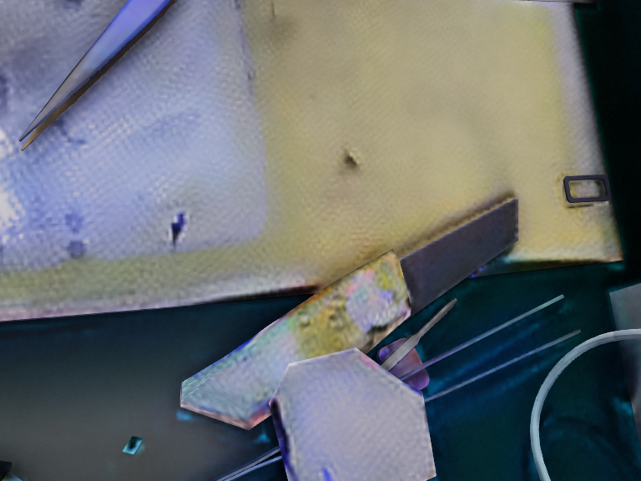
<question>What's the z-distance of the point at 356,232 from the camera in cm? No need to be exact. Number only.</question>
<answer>29</answer>
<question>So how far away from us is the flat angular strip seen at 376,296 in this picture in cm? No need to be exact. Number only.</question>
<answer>28</answer>
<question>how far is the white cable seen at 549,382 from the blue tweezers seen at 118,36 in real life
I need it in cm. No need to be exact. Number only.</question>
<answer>17</answer>
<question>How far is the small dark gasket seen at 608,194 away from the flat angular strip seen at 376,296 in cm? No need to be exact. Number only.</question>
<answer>9</answer>
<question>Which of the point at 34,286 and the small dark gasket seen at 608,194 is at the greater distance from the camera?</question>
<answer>small dark gasket seen at 608,194</answer>
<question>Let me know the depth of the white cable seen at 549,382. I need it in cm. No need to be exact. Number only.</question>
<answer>28</answer>
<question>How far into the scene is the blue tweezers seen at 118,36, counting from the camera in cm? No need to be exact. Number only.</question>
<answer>28</answer>
